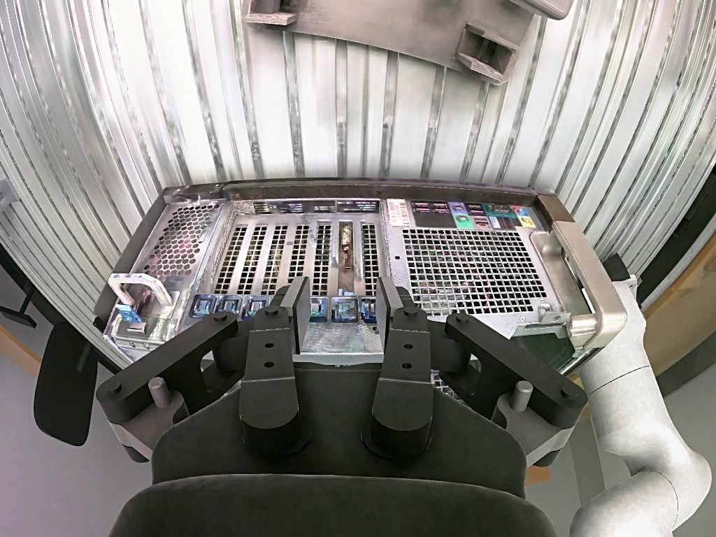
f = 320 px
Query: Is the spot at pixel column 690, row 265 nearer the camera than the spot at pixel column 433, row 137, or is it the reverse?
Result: the spot at pixel column 433, row 137
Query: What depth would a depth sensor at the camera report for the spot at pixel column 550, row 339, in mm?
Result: 294 mm
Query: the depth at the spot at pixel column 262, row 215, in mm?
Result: 302 mm
